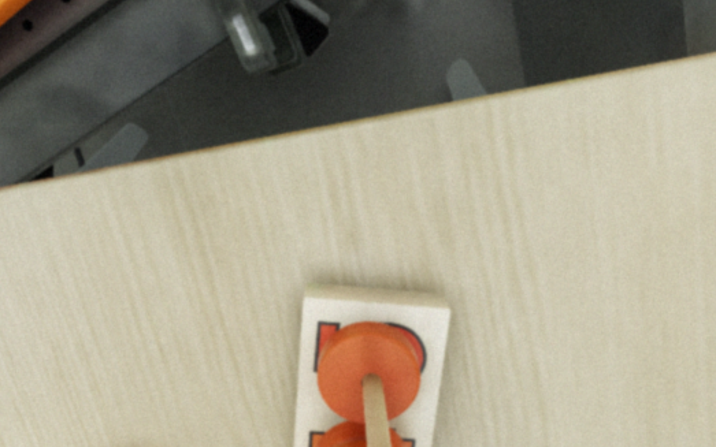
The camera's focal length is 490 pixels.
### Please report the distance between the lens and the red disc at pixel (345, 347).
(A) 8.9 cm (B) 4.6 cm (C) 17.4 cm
(C)

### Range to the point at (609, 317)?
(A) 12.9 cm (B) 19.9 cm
(B)

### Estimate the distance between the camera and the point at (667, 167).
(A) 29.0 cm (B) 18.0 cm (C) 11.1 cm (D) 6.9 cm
(B)

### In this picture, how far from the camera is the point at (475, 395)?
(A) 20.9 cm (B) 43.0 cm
(A)

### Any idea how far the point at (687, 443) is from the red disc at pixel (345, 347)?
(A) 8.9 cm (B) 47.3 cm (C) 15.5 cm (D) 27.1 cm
(C)

